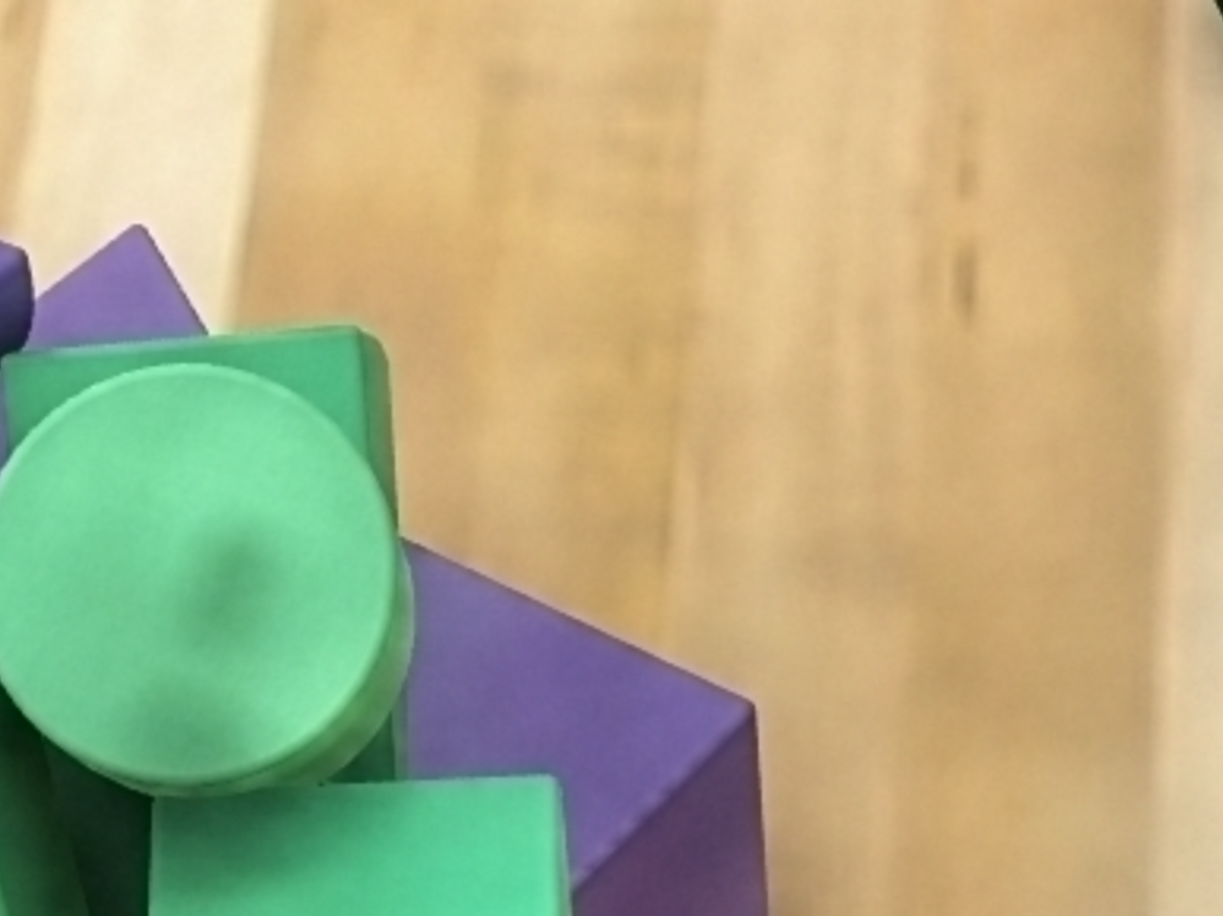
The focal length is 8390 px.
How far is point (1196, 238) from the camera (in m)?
0.944
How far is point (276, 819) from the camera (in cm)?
76.2
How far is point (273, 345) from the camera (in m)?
0.814
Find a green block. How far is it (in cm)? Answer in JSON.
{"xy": [222, 570], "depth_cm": 74.2}
